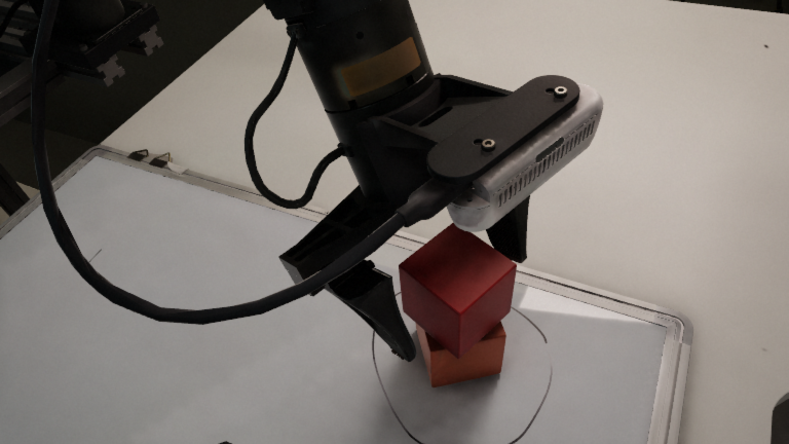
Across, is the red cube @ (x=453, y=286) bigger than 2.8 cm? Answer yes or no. yes
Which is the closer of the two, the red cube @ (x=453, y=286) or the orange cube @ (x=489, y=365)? the red cube
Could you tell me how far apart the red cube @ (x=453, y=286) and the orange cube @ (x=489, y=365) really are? ~8.7 cm
